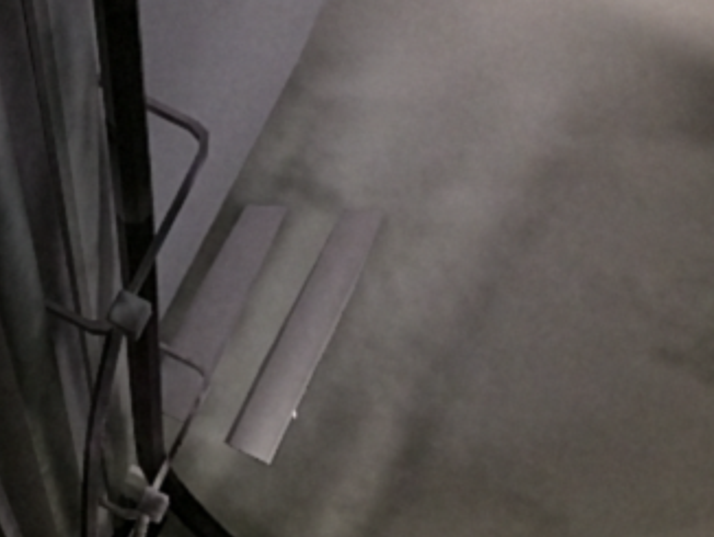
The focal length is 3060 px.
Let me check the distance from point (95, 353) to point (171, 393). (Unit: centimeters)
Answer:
The actual distance between point (95, 353) and point (171, 393) is close to 13.2 centimeters.
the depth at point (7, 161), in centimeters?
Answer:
Point (7, 161) appears at a camera distance of 34.4 centimeters.
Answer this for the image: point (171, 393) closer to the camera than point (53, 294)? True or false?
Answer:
false
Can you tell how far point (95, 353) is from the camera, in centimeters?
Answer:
The range from the camera to point (95, 353) is 49.1 centimeters.
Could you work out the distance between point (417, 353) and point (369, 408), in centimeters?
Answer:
The straight-line distance between point (417, 353) and point (369, 408) is 1.5 centimeters.
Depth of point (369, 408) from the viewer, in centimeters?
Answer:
The depth at point (369, 408) is 62.4 centimeters.
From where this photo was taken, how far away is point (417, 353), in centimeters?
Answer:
Point (417, 353) appears at a camera distance of 62.7 centimeters.
